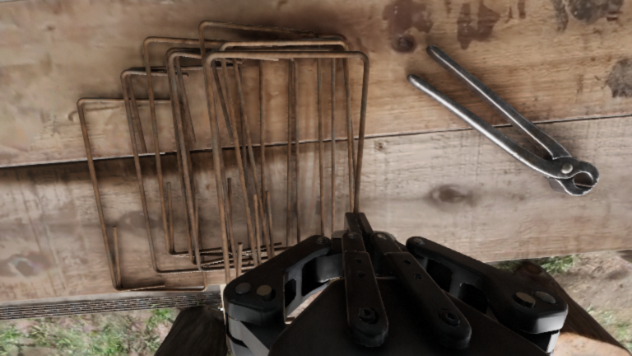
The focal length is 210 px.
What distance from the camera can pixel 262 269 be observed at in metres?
0.091

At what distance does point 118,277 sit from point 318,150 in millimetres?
270

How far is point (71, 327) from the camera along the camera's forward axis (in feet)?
3.933

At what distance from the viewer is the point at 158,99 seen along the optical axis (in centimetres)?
20.9

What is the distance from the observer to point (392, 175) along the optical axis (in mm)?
231

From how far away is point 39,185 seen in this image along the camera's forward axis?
0.228 meters

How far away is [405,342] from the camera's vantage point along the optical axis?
0.063 m

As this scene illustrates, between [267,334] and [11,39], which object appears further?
[11,39]

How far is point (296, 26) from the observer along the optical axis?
20.3 centimetres

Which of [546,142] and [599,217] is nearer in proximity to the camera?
[546,142]

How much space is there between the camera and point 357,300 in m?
0.070

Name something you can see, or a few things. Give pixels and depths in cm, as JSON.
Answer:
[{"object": "rusty stirrup", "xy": [213, 137], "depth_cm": 14.7}]

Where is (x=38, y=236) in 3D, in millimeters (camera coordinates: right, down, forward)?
(-310, 65, 239)

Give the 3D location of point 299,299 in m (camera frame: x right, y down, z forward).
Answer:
(-0.008, 0.059, 0.104)

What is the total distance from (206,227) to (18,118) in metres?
0.213

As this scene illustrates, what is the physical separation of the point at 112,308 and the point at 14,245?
4.454 ft

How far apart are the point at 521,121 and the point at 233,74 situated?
286 millimetres

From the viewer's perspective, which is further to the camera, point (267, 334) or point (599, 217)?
point (599, 217)
